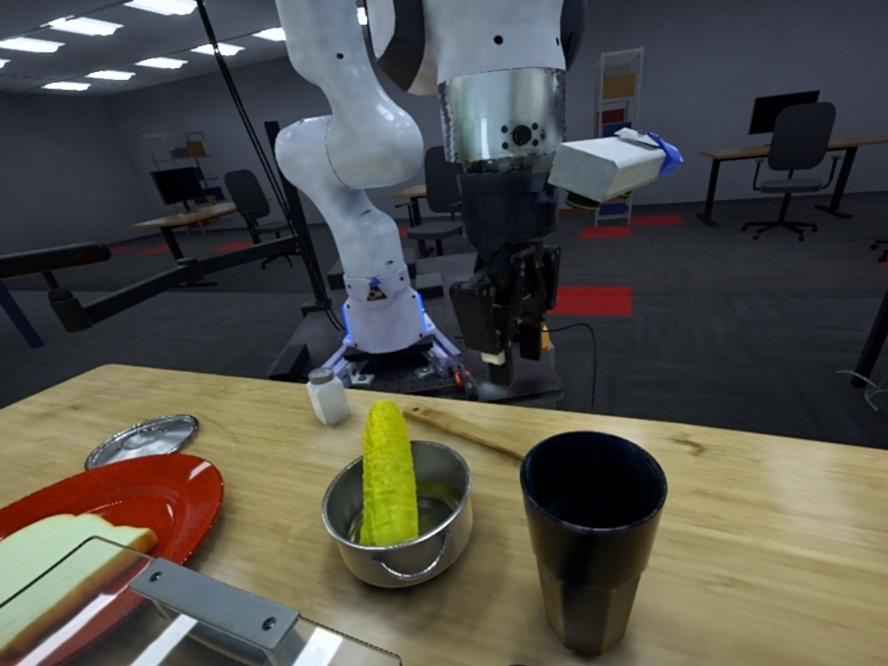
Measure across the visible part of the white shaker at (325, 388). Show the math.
Actual size: about 7.2 cm
Edge pixels: (318, 368), (337, 421)
Size in the image = sqrt((337 - 318)^2 + (421 - 368)^2) = 56 px
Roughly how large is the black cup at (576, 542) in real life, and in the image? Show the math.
Actual size: about 13.5 cm
Edge pixels: (553, 630), (606, 433)
Size in the image = sqrt((606 - 553)^2 + (630 - 433)^2) = 204 px
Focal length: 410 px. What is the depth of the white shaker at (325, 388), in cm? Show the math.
Depth = focal length * actual size / size in the image = 410 * 7.2 / 56 = 52.7 cm
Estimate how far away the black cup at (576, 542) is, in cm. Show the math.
Depth = focal length * actual size / size in the image = 410 * 13.5 / 204 = 27.1 cm
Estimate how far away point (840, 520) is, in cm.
33.5
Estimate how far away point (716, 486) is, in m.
0.38
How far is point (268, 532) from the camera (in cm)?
38.0
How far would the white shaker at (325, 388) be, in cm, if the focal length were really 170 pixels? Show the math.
Depth = focal length * actual size / size in the image = 170 * 7.2 / 56 = 21.9 cm
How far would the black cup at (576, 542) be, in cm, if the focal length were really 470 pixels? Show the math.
Depth = focal length * actual size / size in the image = 470 * 13.5 / 204 = 31.1 cm
